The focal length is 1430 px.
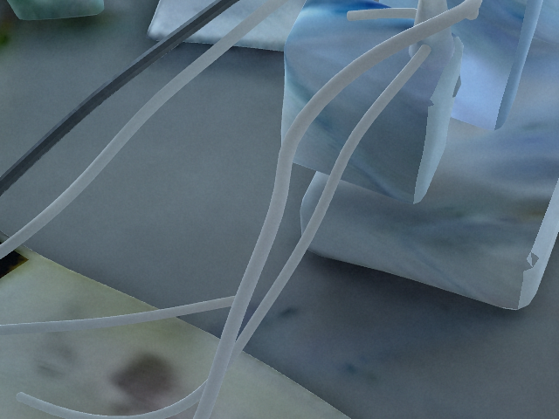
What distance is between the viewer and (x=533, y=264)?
420 millimetres

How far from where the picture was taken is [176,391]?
426 mm

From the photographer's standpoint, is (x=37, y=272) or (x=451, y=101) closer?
(x=451, y=101)

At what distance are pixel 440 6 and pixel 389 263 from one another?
111mm

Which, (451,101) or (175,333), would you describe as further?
(175,333)

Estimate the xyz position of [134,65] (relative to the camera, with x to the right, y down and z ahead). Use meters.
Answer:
(-0.040, -0.039, 0.394)

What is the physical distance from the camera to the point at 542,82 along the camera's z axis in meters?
0.46

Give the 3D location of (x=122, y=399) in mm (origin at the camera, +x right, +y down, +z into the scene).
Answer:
(-47, 56, 426)

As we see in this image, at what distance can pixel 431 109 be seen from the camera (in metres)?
0.38

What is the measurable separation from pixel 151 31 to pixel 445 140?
127 mm

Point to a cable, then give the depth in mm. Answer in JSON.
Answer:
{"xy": [187, 32], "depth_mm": 392}

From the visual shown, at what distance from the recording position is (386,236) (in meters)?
0.43

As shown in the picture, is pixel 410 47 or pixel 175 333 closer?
pixel 410 47

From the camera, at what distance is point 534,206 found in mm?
430

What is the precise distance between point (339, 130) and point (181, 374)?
0.09m

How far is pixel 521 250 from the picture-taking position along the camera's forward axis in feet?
1.38

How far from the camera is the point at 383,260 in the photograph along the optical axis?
441 mm
